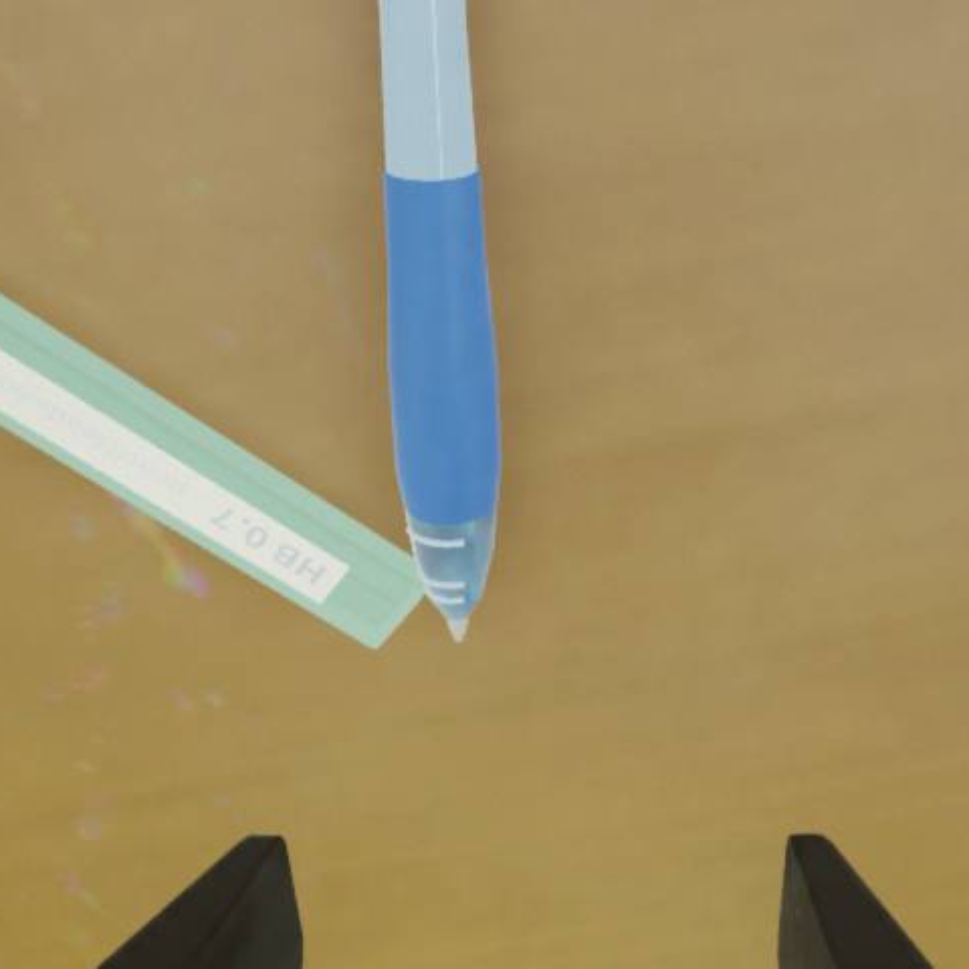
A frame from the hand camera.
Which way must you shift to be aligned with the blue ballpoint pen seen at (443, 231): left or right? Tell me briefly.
Left, as far as I can tell.

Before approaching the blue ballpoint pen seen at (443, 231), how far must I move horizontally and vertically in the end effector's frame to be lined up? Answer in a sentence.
Aligning the claw with the blue ballpoint pen seen at (443, 231) in gripper coordinates takes 1.0 centimeters left and 4.4 centimeters up.

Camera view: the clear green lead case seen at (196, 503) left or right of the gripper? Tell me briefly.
Easy: left.

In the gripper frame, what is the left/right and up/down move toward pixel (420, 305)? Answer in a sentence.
Move the gripper 1.3 centimeters left and 3.7 centimeters up.

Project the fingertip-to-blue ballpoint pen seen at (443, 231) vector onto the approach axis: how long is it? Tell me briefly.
Approx. 4.0 centimeters.

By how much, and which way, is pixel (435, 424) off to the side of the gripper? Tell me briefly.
Just about 1.2 centimeters left.

